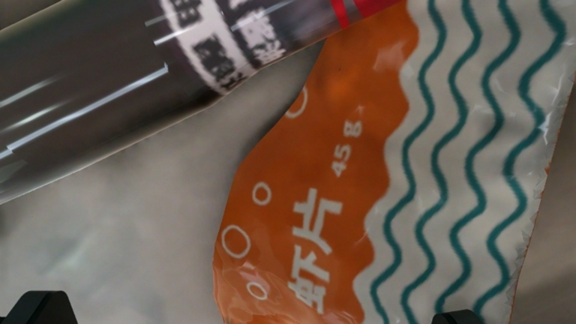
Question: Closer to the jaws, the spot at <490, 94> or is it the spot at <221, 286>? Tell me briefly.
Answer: The closer one is the spot at <221, 286>.

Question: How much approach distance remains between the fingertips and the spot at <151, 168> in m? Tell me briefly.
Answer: Looks like 0.038 meters.

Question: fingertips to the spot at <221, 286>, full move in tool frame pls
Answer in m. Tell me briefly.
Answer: Move 0.013 meters left, 0.021 meters down and 0.023 meters forward.

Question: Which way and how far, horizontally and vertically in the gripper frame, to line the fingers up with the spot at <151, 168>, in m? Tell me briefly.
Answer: Move the gripper 0.035 meters left and 0.015 meters up.

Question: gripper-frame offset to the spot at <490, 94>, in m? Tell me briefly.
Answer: Go 0.050 meters right, 0.051 meters up and 0.007 meters forward.

